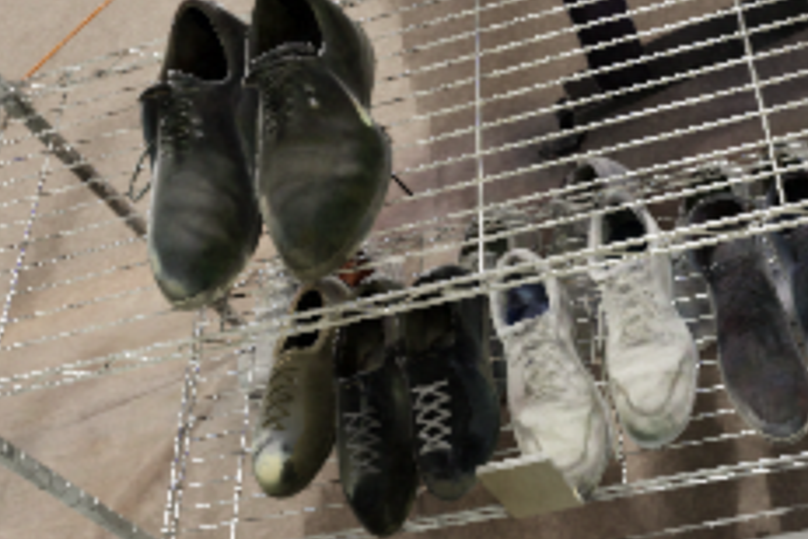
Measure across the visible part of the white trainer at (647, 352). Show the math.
Physical span ≈ 10.6 cm
Edge pixels: (602, 364), (695, 340)
Span in pixels = √((695 − 602)² + (364 − 340)²) = 96 px
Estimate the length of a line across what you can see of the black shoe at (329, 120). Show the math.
Physical span ≈ 9.7 cm
Edge pixels: (259, 130), (370, 115)
Span in pixels = √((370 − 259)² + (130 − 115)²) = 112 px
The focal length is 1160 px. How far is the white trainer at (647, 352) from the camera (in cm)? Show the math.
Distance = focal length × physical span / span in pixels = 1160 × 10.6 / 96 = 128.1 cm
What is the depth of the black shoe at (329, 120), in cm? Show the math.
Distance = focal length × physical span / span in pixels = 1160 × 9.7 / 112 = 100.5 cm
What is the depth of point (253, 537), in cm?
154.2
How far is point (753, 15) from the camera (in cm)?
169.3
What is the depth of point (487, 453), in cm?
129.8
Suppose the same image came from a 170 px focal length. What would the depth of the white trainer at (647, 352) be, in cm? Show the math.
Distance = focal length × physical span / span in pixels = 170 × 10.6 / 96 = 18.8 cm
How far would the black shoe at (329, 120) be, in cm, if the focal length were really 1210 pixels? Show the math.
Distance = focal length × physical span / span in pixels = 1210 × 9.7 / 112 = 104.8 cm
